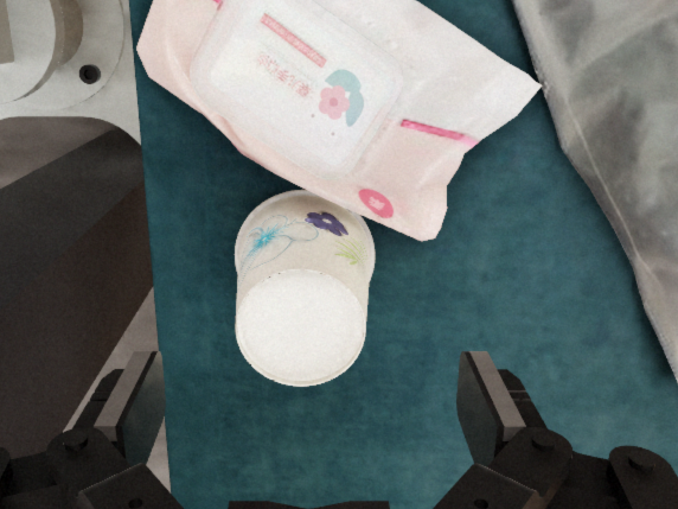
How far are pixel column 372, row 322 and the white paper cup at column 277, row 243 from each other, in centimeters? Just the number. 9.7
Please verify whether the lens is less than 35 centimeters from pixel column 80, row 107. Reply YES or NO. NO.
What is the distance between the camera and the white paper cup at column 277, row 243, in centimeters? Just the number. 26.6
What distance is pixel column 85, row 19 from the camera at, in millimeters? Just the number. 751
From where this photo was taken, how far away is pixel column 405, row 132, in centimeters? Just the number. 26.6
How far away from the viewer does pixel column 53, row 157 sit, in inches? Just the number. 40.2
